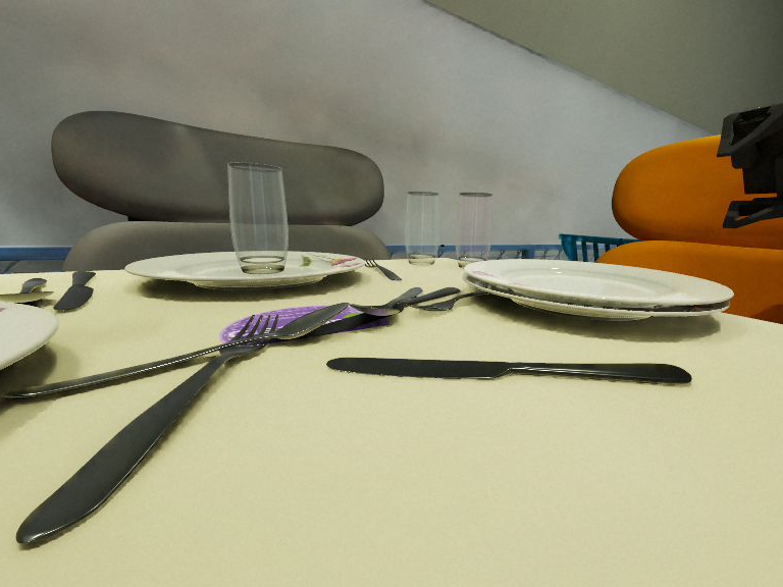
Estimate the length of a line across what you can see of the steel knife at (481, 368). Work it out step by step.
Physical size ≈ 21.5 cm
Edge pixels: (326, 365), (690, 374)
Size in pixels = √((690 - 326)² + (374 - 365)²) = 364 px
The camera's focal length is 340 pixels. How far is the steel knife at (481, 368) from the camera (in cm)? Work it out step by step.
Depth = focal length · physical size / size in pixels = 340 · 21.5 / 364 = 20.1 cm
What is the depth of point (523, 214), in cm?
160.9
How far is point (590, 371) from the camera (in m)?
0.200
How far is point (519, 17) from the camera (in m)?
1.359
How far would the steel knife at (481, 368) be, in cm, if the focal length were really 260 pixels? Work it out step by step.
Depth = focal length · physical size / size in pixels = 260 · 21.5 / 364 = 15.4 cm
